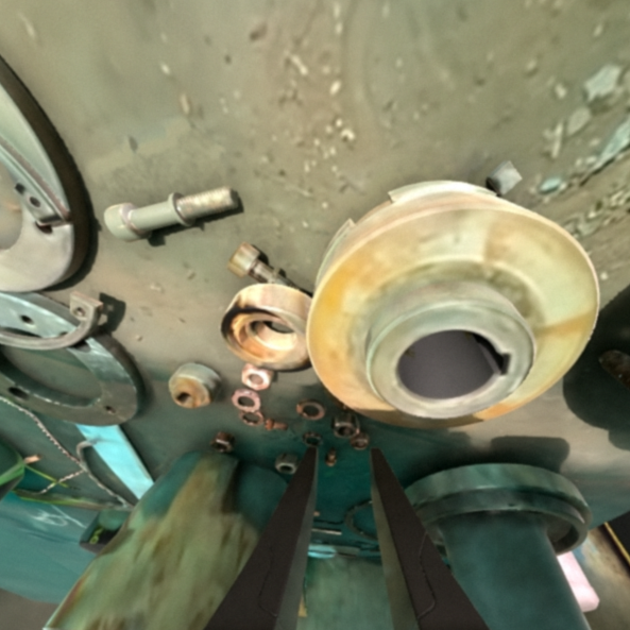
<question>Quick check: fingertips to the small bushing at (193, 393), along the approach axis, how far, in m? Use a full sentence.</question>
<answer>Ignoring sideways offset, the small bushing at (193, 393) is ahead of the fingertips along the gripper's axis by 0.007 meters.</answer>
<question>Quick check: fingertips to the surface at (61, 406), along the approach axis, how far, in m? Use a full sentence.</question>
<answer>Ignoring sideways offset, the surface at (61, 406) is ahead of the fingertips along the gripper's axis by 0.021 meters.</answer>
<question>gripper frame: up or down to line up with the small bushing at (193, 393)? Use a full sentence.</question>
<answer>For pointing at the small bushing at (193, 393), the required vertical shift in the end effector's frame is up.</answer>
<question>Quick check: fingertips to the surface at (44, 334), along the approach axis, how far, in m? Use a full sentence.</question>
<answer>Ignoring sideways offset, the surface at (44, 334) is ahead of the fingertips along the gripper's axis by 0.015 meters.</answer>
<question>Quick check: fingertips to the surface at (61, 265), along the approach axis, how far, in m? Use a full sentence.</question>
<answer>Ignoring sideways offset, the surface at (61, 265) is ahead of the fingertips along the gripper's axis by 0.011 meters.</answer>
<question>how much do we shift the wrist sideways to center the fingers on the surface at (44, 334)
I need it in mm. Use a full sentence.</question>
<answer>For the fingers to line up with the surface at (44, 334), the hand should shift 119 millimeters left.</answer>
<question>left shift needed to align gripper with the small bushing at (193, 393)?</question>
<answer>yes</answer>
